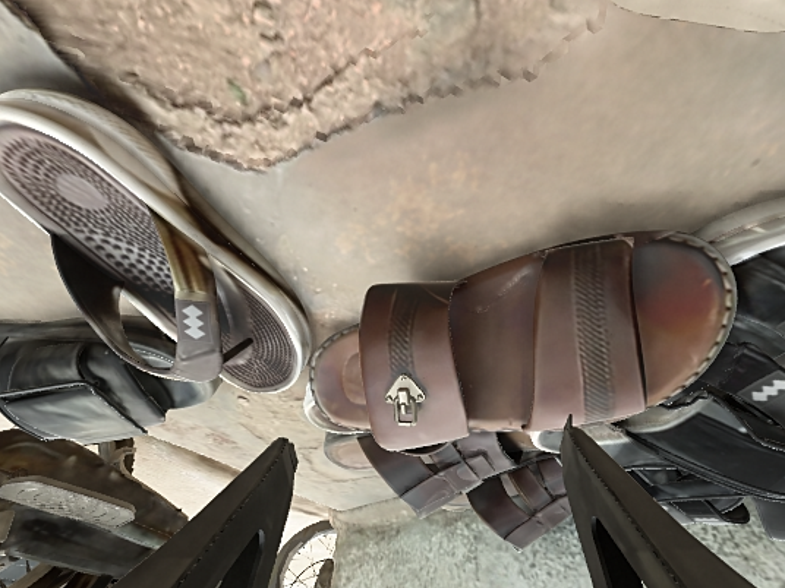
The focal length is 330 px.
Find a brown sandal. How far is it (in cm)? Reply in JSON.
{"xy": [472, 348], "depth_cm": 23.9}
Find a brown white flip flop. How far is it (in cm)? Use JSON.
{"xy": [135, 215], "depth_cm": 20.4}
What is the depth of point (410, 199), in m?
0.22
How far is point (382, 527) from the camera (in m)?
0.59
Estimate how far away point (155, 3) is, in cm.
17.5
